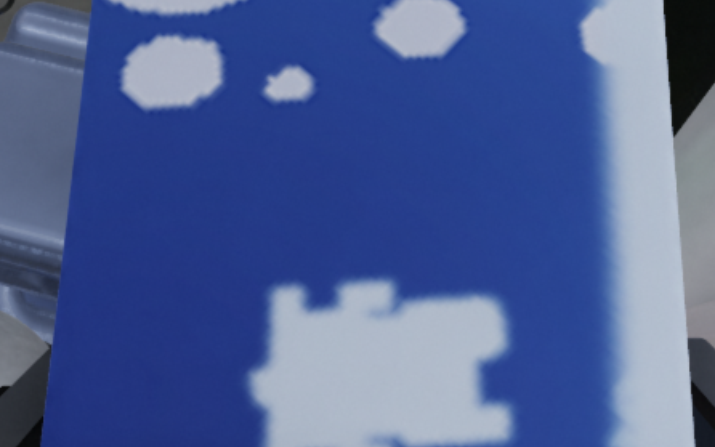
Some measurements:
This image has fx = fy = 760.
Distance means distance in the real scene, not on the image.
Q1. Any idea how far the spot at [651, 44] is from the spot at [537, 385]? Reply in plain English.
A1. The real-world distance between the spot at [651, 44] and the spot at [537, 385] is approximately 3.0 centimetres.

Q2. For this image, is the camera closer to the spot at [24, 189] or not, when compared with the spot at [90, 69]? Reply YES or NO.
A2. NO

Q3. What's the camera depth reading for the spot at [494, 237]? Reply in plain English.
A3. The z-distance from the camera to the spot at [494, 237] is 5.9 centimetres.

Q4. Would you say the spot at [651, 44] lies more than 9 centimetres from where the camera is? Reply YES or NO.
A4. NO

